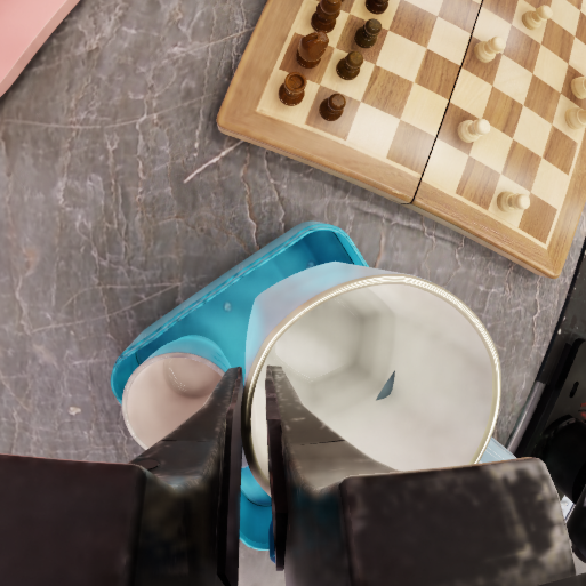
In camera coordinates, pixel (x=7, y=217) has a depth of 12.4 in.
In camera coordinates, pixel (x=543, y=406) has a depth of 15.0 in.
Taking depth into account, pixel (x=403, y=177) and pixel (x=543, y=406) are 9.6 in apart.
The distance from pixel (x=165, y=46) to pixel (x=544, y=356) is 16.0 in.
The nearer to the camera, of pixel (x=165, y=46) and pixel (x=544, y=356), is pixel (x=165, y=46).
The camera is separated from pixel (x=403, y=177) by 12.4 in.
From where the picture was taken, pixel (x=239, y=13) is about 12.2 in away.
